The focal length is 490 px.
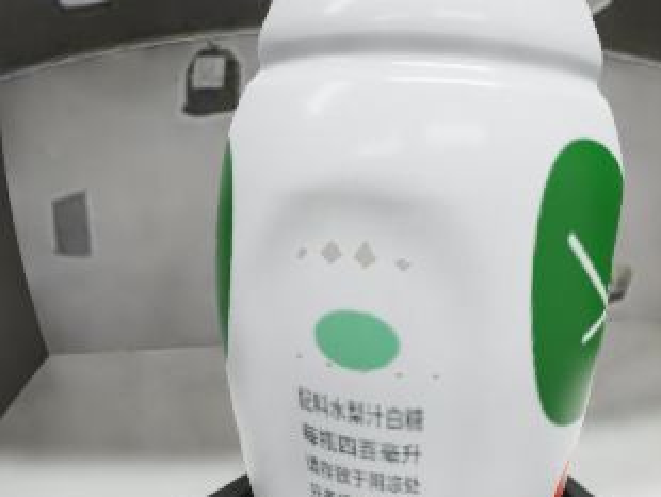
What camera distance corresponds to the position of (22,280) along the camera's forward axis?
317 millimetres

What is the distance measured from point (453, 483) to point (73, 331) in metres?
0.36

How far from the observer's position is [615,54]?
0.27 meters

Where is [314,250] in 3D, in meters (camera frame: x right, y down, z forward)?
(-0.002, 0.000, 0.050)

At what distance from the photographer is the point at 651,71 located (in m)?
0.28

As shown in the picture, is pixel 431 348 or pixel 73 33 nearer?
pixel 431 348

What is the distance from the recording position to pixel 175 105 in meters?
0.29

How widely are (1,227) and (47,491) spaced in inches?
7.15

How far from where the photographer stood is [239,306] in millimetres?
58

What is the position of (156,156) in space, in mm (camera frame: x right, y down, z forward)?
(-113, -60, 300)

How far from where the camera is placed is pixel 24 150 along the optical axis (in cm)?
29.5

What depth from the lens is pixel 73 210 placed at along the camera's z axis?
309mm

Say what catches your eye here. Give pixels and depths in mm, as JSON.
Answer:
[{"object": "white plastic bottle", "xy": [393, 269], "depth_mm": 47}]

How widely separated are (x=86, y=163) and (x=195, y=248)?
96 mm

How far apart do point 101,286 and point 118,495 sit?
163 mm

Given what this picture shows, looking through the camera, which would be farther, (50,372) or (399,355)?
(50,372)

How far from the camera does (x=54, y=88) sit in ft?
0.93

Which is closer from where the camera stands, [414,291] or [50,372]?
[414,291]
